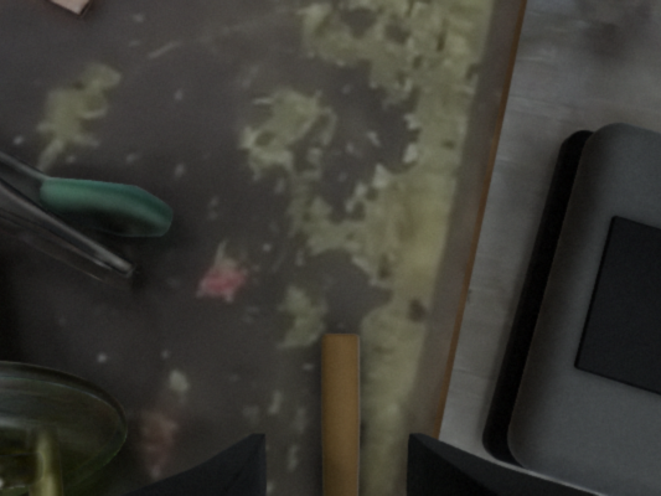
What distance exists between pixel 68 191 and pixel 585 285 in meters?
0.767

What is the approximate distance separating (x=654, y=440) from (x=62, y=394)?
827 millimetres

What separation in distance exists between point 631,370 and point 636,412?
52mm

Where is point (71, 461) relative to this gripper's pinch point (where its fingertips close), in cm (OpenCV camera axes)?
(-6.0, 0.7, 1.9)

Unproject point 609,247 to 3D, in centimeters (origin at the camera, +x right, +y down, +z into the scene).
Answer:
(34.7, -0.1, 80.6)

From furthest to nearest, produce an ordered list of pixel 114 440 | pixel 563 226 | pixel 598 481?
pixel 563 226
pixel 598 481
pixel 114 440

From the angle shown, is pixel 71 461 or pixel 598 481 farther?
pixel 598 481

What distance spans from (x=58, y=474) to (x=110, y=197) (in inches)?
2.32

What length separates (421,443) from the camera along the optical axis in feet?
0.353

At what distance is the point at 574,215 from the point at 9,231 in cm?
79.9

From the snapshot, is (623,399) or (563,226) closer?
(623,399)

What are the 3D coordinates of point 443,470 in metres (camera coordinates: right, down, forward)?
(0.016, 0.032, 0.093)

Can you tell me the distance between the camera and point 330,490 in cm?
14.3

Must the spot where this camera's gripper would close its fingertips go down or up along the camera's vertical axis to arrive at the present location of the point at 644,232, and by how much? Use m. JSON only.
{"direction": "up", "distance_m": 0.061}

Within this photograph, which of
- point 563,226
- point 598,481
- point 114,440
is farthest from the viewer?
point 563,226

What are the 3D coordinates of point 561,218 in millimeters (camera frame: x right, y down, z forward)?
(323, -41, 906)

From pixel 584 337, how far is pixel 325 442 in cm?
72.0

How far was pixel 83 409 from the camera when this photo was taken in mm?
123

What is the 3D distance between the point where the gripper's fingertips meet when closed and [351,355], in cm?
3.0

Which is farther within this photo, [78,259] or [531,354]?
[531,354]

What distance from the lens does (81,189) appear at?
143 millimetres

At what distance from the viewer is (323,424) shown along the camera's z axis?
14.7cm

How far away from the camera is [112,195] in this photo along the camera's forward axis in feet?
0.464

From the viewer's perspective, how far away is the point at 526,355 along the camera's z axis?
2.884 ft

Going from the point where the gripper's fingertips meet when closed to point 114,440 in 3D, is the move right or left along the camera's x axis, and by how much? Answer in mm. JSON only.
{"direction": "left", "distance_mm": 48}

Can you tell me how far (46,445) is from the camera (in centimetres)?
12.0

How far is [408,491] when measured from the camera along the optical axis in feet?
0.393
